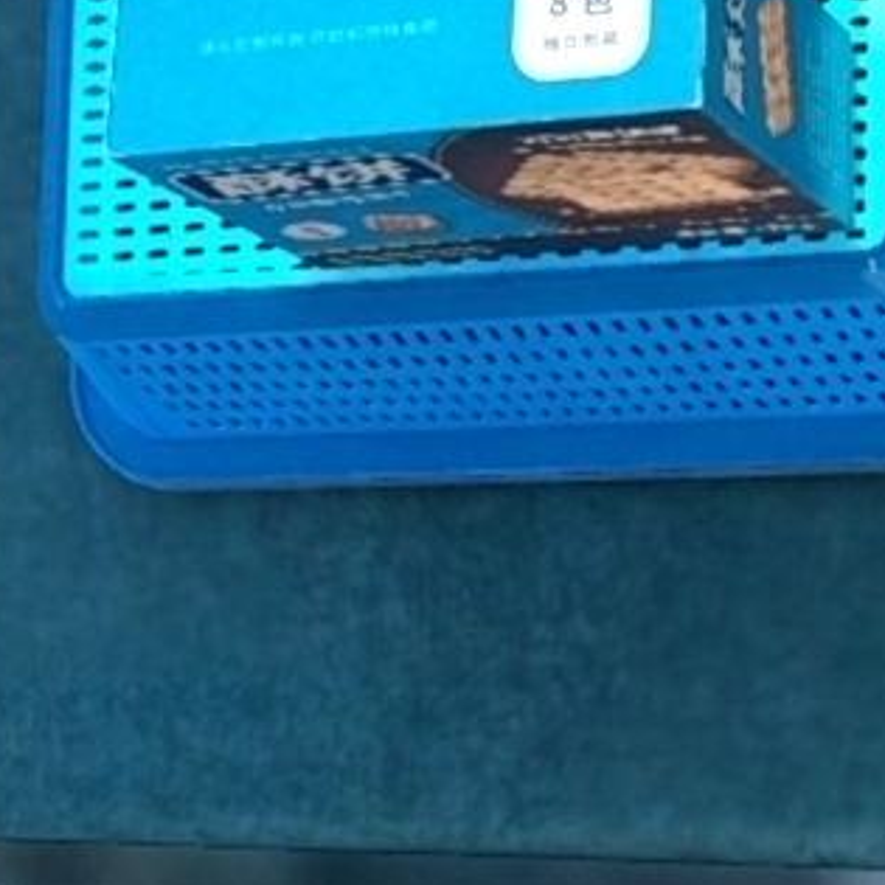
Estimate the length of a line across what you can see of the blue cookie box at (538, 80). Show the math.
Real span ≈ 20.5 cm
Edge pixels: (107, 112), (851, 58)
Apparent span = √((851 − 107)² + (112 − 58)²) = 746 px
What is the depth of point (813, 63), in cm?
91.0
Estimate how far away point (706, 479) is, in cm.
105.8
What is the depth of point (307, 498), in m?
1.120
